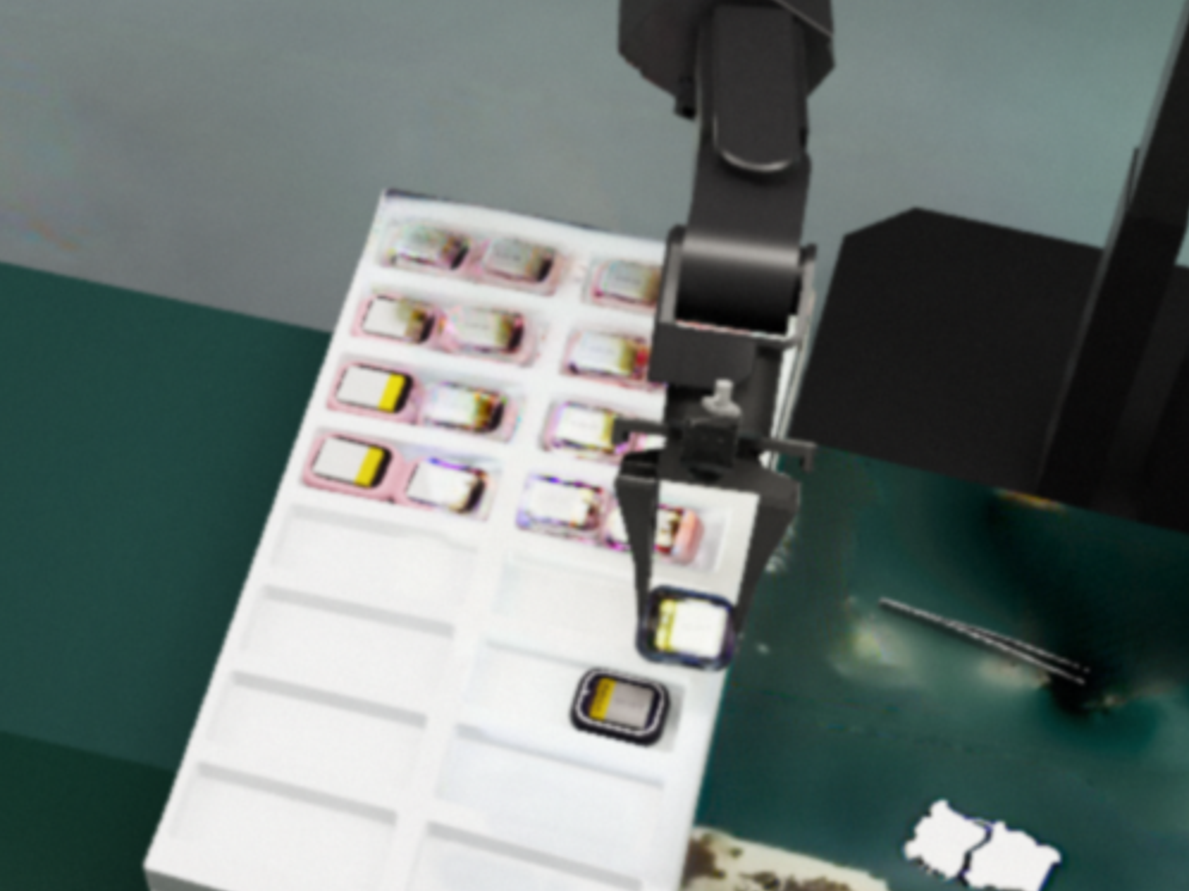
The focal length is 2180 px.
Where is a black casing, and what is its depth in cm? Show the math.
Position in the image: (624, 708)
Edge pixels: (575, 695), (668, 719)
Apparent span = √((668 - 575)² + (719 - 695)²) = 96 px
Real span ≈ 5.0 cm
Distance = focal length · real span / apparent span = 2180 · 5.0 / 96 = 113.5 cm
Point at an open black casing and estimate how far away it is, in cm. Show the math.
Position in the image: (695, 615)
Edge pixels: (637, 620), (737, 637)
Apparent span = √((737 - 637)² + (637 - 620)²) = 101 px
Real span ≈ 5.2 cm
Distance = focal length · real span / apparent span = 2180 · 5.2 / 101 = 112.2 cm
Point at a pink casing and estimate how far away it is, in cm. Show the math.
Position in the image: (390, 400)
Edge pixels: (332, 383), (422, 400)
Apparent span = √((422 - 332)² + (400 - 383)²) = 92 px
Real span ≈ 5.3 cm
Distance = focal length · real span / apparent span = 2180 · 5.3 / 92 = 125.6 cm
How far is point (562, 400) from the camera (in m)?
1.264
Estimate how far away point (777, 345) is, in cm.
107.5
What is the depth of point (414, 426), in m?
1.236
